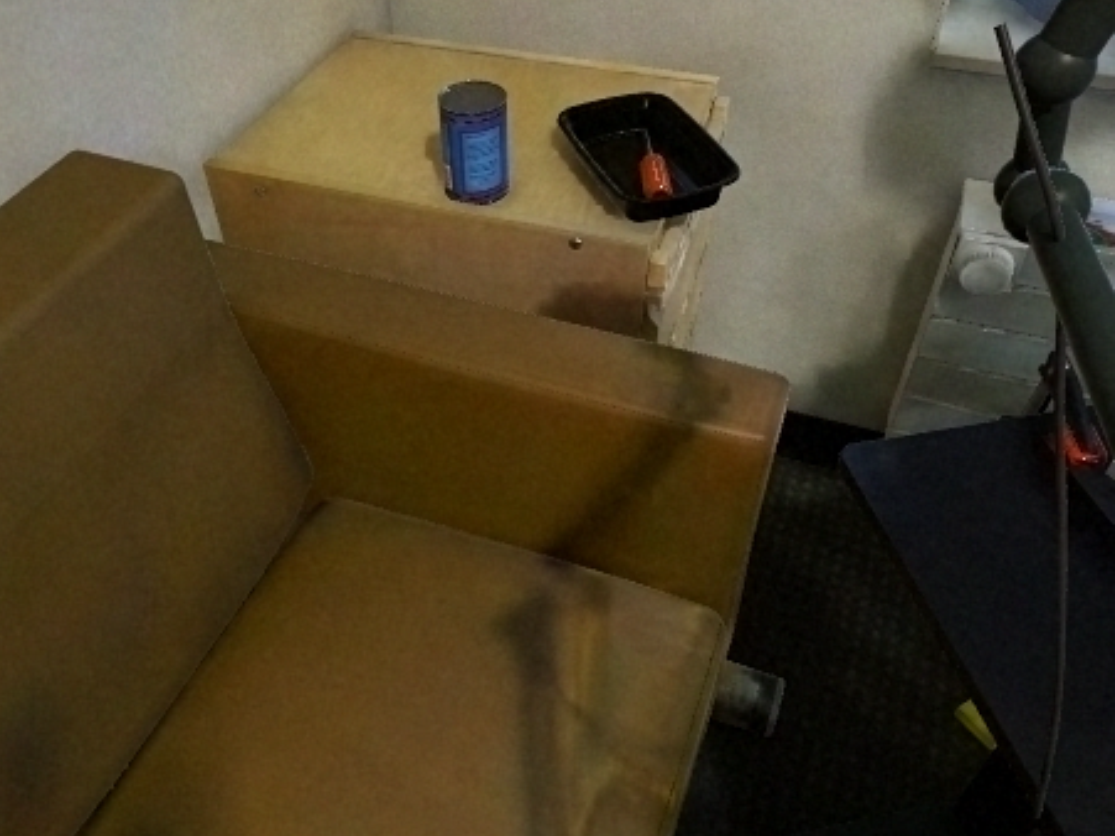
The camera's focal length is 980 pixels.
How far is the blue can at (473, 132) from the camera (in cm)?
105.1
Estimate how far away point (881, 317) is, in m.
1.54
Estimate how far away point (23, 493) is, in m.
0.81
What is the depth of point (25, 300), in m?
0.81
